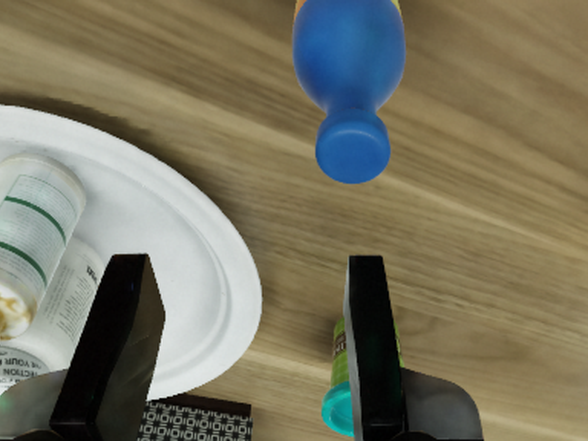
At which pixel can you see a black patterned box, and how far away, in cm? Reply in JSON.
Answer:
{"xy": [190, 403], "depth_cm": 40.3}

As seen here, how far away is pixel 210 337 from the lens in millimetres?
338

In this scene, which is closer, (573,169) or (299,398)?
(573,169)

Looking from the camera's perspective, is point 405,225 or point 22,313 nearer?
point 22,313

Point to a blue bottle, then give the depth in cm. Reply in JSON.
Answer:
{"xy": [365, 75], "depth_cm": 14.5}

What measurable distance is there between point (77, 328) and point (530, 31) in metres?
0.237

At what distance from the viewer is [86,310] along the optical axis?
0.976 feet

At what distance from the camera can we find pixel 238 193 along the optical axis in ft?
0.933

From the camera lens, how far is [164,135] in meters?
0.264

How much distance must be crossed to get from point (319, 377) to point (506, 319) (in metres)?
0.125

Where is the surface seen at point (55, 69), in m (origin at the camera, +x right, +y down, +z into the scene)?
(-0.096, -0.061, 0.244)

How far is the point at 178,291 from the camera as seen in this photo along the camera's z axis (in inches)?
13.14

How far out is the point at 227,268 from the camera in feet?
0.949

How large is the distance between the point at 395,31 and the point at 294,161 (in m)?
0.119

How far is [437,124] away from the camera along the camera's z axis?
25.2 cm

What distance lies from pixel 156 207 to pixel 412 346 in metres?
0.176

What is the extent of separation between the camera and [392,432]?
91 mm

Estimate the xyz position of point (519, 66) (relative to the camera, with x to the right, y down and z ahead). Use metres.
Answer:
(0.089, -0.061, 0.232)

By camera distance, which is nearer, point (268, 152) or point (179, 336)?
point (268, 152)
